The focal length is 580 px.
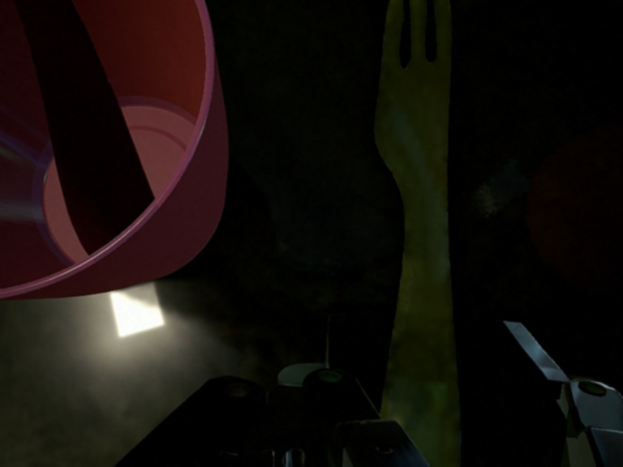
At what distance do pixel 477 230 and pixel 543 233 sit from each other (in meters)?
0.02

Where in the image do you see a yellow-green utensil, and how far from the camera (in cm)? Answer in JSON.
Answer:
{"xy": [427, 409], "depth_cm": 16.2}

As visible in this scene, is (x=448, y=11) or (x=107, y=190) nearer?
(x=107, y=190)

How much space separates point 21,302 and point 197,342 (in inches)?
2.11

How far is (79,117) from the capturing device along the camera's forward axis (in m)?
0.13

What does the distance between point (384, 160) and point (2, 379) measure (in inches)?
5.07

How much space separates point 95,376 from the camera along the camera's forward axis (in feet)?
0.55

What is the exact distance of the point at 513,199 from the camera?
0.18 m

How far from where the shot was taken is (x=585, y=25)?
0.19 m

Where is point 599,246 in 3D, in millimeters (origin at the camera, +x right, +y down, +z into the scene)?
(86, 4, 175)

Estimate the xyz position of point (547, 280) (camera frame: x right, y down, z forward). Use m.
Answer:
(0.070, 0.014, 0.173)

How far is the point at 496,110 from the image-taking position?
0.18 metres

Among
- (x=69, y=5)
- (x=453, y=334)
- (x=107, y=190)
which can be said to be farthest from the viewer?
(x=453, y=334)

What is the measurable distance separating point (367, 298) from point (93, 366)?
8.2 centimetres

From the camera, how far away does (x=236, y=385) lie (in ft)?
0.38

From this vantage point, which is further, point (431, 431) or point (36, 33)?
point (431, 431)

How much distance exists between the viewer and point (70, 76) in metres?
0.12

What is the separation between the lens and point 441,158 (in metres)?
0.17
